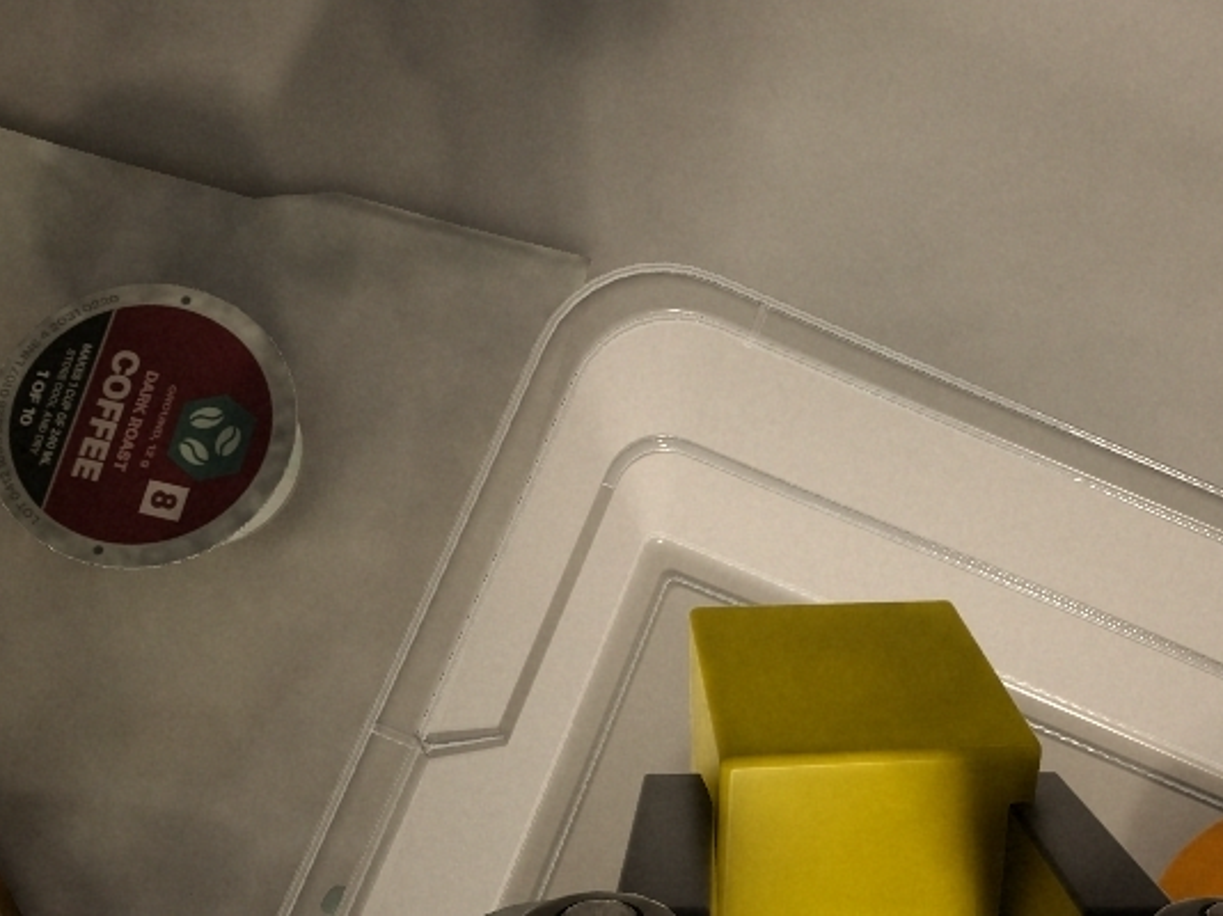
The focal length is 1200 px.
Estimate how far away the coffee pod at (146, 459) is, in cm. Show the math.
True span: about 5.0 cm
Edge pixels: (112, 286), (168, 565)
Span in pixels = sqrt((168 - 112)^2 + (565 - 286)^2) = 285 px
Distance from the camera = focal length * true span / span in pixels = 1200 * 5.0 / 285 = 21.1 cm
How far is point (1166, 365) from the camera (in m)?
0.289
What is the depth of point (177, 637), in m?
0.243
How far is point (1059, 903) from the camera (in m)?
0.092
